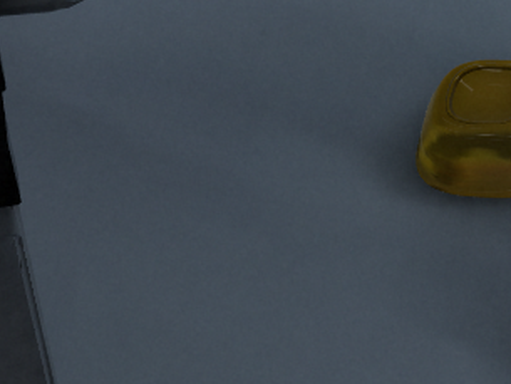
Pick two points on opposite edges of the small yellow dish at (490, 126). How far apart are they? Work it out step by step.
True span: about 8.5 cm
Edge pixels: (496, 60), (496, 197)
Span in pixels = 197 - 60 = 137 px
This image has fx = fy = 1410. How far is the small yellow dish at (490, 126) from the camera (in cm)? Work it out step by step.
Depth = focal length * true span / span in pixels = 1410 * 8.5 / 137 = 87.5 cm
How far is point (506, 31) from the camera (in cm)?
93.1
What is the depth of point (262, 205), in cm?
89.1
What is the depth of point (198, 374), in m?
0.82
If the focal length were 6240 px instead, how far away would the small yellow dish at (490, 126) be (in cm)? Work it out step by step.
Depth = focal length * true span / span in pixels = 6240 * 8.5 / 137 = 387.2 cm
